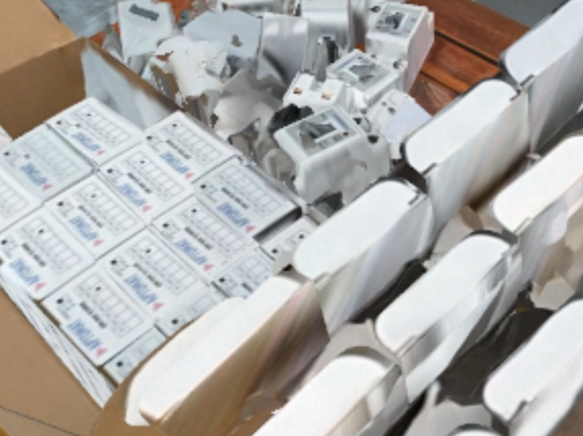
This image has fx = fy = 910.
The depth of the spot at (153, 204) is 512 mm.
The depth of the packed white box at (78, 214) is 514 mm.
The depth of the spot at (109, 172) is 533 mm.
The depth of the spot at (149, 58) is 682 mm.
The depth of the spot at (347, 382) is 244 mm.
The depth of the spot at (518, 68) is 321 mm.
